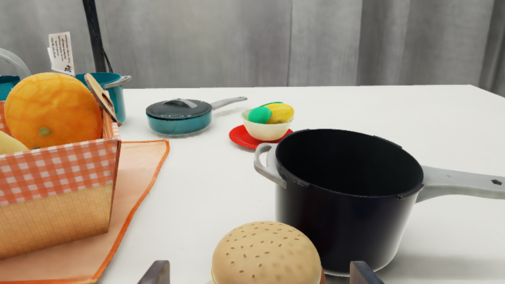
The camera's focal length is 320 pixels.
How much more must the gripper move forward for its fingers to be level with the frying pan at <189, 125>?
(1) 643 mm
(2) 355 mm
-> (2)
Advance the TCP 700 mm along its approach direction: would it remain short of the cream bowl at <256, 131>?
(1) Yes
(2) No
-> (2)
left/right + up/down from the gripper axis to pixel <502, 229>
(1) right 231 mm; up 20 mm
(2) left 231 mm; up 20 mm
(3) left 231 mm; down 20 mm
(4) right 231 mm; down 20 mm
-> (4)
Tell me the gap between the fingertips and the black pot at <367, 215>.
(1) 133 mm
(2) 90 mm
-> (2)
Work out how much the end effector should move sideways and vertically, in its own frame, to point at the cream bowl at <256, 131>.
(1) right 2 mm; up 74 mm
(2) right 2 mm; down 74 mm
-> (1)
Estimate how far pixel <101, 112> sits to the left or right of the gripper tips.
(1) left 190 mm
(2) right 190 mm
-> (1)
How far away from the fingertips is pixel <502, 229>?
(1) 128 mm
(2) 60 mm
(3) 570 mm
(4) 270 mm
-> (4)
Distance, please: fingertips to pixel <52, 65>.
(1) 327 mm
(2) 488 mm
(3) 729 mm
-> (1)
